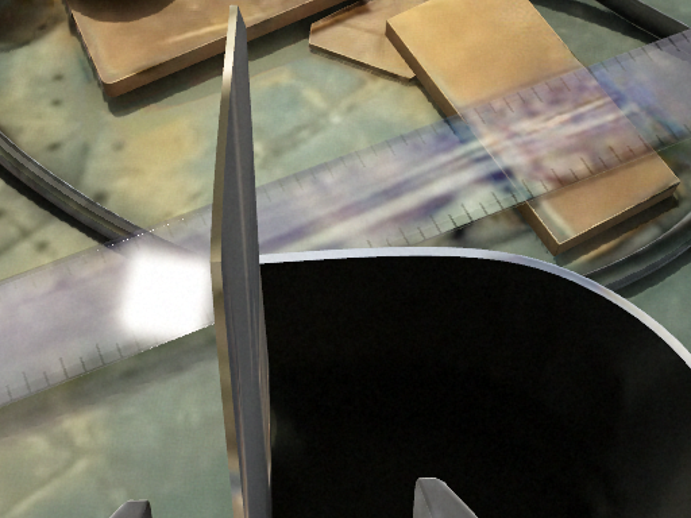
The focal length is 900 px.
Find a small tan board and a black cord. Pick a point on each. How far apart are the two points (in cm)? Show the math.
Small tan board: pixel (505, 30), depth: about 29.1 cm
Black cord: pixel (10, 159), depth: about 26.9 cm
Gap across the image: about 16.0 cm
Depth gap = 29.1 - 26.9 = 2.2 cm
Straight-line distance = sqrt(gap across the image^2 + depth gap^2) = sqrt(16.0^2 + 2.2^2) = 16.2 cm
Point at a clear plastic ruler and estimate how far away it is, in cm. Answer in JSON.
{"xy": [424, 161], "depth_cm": 26.5}
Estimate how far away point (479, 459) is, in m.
0.231
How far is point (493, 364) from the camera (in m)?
0.216
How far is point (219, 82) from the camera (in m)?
0.295
